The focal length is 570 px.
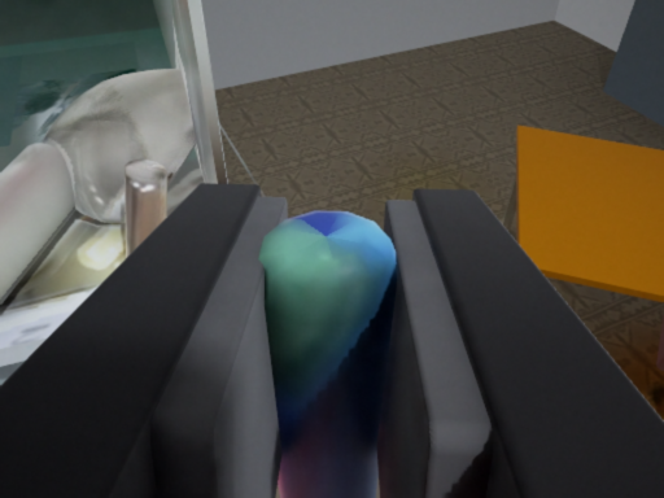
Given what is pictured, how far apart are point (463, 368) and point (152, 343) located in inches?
0.69

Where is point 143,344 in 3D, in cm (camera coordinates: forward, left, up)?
(3.2, 1.1, -0.5)

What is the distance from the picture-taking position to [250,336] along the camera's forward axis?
0.038 m

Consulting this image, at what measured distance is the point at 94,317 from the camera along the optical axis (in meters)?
0.034

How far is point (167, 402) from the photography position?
0.028 meters

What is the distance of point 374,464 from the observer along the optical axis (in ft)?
0.217

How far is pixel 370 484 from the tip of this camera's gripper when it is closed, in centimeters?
2.3

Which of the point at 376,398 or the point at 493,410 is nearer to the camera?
the point at 493,410

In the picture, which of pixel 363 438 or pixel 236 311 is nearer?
pixel 236 311

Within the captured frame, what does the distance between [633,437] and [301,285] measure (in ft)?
0.077

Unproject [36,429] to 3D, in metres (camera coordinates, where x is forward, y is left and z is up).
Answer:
(0.025, 0.013, -0.008)

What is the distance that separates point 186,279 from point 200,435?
1.4 cm

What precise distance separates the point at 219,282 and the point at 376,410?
0.080 ft

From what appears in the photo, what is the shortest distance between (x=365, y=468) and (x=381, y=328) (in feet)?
0.081

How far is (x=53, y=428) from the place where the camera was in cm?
2.5

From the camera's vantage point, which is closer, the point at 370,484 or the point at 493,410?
the point at 493,410

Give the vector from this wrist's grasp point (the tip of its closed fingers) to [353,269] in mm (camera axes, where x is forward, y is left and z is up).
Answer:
(-23, -1, 5)

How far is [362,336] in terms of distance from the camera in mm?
45

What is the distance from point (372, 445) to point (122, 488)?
0.041m

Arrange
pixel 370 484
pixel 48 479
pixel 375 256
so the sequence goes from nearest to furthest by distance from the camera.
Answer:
pixel 48 479 → pixel 375 256 → pixel 370 484

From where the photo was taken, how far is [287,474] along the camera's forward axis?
6.5 cm

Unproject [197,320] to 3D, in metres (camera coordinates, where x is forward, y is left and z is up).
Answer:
(0.036, 0.008, -0.005)

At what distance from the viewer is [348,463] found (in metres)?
0.060

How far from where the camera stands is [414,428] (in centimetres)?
3.2

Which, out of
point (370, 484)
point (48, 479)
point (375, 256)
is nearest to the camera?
point (48, 479)
